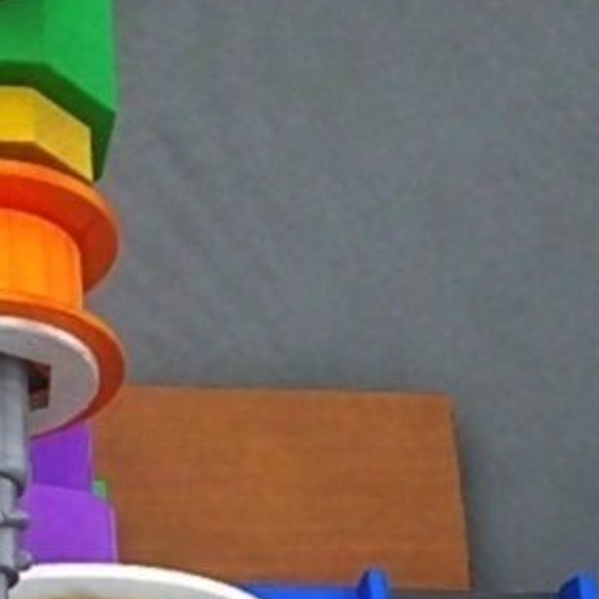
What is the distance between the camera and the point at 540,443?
23.6 inches.
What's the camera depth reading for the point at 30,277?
15.6 inches.
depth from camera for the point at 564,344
24.0 inches.
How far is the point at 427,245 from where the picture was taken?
24.2 inches.
